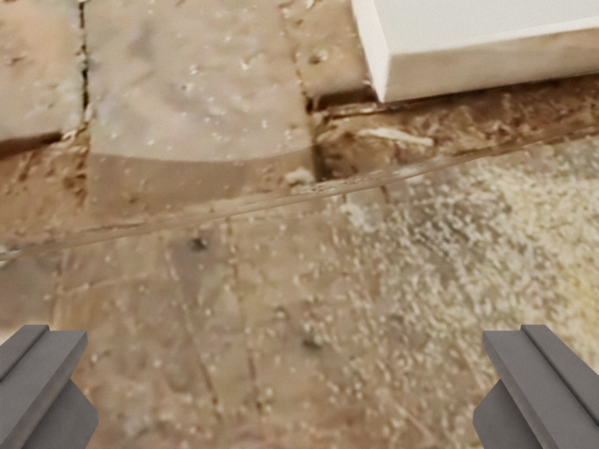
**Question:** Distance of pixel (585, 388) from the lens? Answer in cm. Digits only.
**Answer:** 8.4

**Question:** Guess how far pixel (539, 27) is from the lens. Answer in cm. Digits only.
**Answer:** 31.4

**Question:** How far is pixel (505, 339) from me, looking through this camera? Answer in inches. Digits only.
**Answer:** 4.0

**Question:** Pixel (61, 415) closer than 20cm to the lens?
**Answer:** Yes

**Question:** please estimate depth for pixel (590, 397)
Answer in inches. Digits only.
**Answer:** 3.2

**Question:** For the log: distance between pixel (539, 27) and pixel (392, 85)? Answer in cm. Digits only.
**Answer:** 8.8

